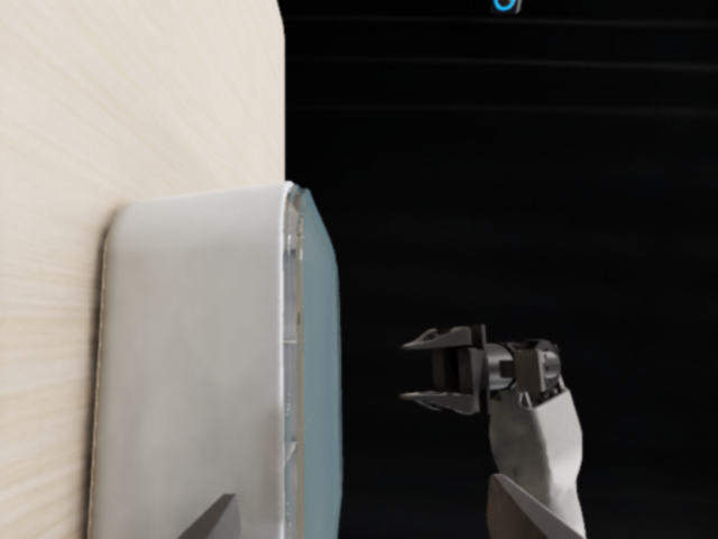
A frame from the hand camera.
the surface at (10, 227) sideways distance from gripper	4.4 in to the left
alignment offset from the gripper axis to the surface at (66, 208)	4.4 in to the left and 2.3 in up
lateral correction for the surface at (144, 473)	Left
